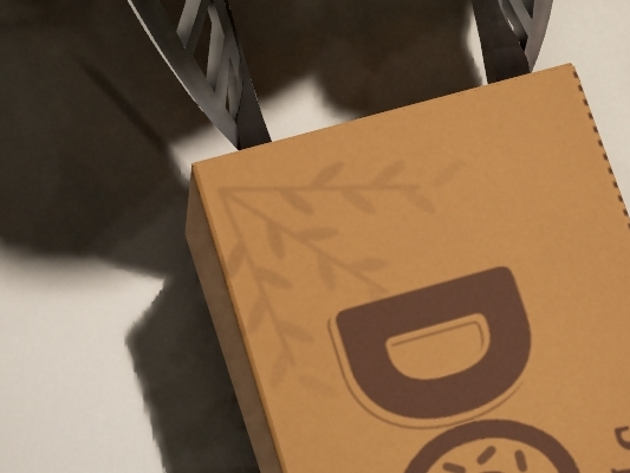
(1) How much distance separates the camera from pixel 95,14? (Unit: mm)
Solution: 755 millimeters
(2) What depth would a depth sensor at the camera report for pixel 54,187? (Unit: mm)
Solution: 736 millimeters
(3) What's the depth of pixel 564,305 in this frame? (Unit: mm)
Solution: 666 millimeters
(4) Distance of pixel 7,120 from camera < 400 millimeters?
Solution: No
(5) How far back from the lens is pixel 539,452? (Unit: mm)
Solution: 653 millimeters
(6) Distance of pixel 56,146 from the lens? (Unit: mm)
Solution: 740 millimeters
